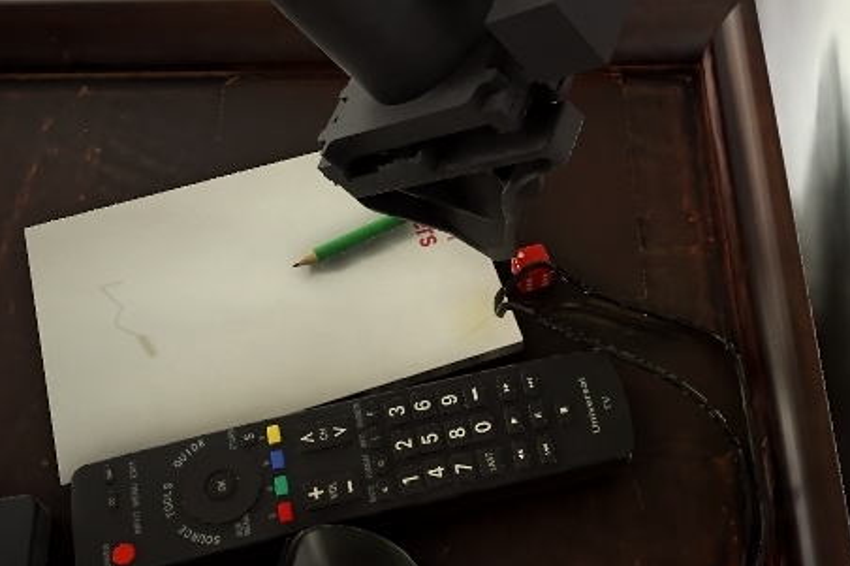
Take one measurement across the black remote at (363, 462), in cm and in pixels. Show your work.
True size ≈ 21.4 cm
Edge pixels: (73, 531), (625, 401)
Size in pixels = √((625 - 73)² + (531 - 401)²) = 567 px
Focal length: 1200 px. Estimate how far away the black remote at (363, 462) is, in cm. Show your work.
Distance from the camera = focal length × true size / size in pixels = 1200 × 21.4 / 567 = 45.3 cm
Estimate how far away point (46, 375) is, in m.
0.49
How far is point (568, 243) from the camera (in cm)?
54.4
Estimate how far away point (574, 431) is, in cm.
47.1
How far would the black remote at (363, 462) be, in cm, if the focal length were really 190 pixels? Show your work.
Distance from the camera = focal length × true size / size in pixels = 190 × 21.4 / 567 = 7.2 cm
